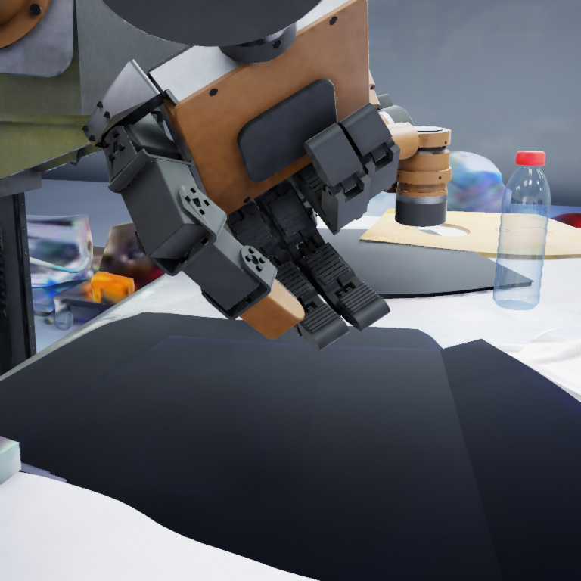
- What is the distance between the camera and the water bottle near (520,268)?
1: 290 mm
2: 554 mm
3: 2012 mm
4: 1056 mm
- 4
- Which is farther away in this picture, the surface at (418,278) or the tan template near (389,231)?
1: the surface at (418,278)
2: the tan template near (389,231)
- 2
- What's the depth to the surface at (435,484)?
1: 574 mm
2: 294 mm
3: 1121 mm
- 1
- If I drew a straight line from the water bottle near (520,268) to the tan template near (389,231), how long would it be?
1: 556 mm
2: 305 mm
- 1
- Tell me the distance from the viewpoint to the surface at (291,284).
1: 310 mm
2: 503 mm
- 2
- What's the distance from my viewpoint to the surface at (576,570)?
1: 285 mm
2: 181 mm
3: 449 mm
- 3
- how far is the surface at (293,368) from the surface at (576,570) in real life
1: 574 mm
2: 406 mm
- 2
